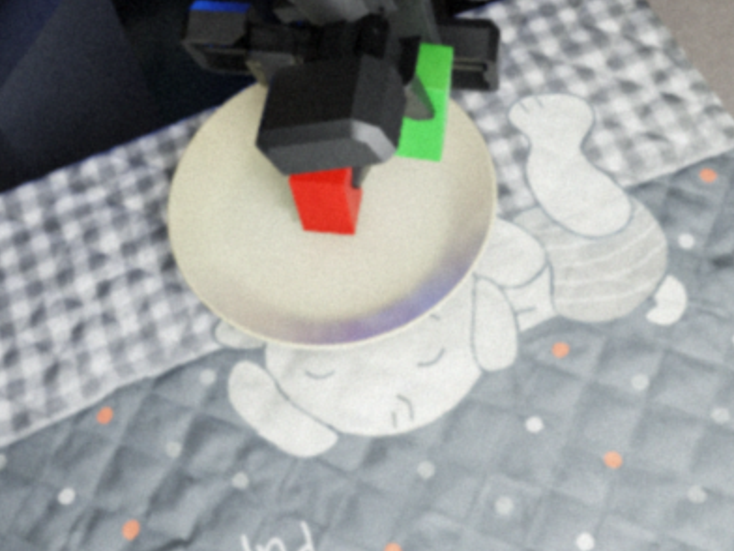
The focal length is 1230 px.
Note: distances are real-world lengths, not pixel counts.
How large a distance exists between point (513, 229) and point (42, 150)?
37.1 cm

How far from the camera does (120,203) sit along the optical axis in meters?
0.78

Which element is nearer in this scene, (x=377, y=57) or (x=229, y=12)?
(x=377, y=57)

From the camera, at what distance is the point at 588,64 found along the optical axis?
0.79 metres

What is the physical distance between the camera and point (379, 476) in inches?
26.54

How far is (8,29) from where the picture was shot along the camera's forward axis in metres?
0.85

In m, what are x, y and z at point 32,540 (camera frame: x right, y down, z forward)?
(-0.182, 0.144, 0.676)

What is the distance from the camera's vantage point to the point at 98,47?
92.5 centimetres

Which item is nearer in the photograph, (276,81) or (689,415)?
(276,81)

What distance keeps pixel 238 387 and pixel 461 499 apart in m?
0.14

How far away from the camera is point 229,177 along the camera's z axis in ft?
2.52

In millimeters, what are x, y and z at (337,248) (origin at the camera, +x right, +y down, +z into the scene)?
(-17, -16, 742)

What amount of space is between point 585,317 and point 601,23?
0.21 metres

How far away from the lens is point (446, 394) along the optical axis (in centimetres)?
69.4

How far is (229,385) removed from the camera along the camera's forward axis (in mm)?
710

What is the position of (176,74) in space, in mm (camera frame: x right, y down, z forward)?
(-228, -242, 1473)

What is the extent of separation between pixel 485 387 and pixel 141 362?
7.94 inches

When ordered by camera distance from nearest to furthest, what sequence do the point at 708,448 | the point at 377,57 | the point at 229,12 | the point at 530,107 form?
the point at 377,57 → the point at 708,448 → the point at 229,12 → the point at 530,107

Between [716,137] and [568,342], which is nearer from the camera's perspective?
[568,342]

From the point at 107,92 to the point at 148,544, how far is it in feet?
1.37

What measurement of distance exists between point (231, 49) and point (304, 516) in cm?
27.9

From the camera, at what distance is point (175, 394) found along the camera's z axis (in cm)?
71.0

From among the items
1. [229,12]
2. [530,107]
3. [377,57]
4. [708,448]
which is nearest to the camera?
[377,57]
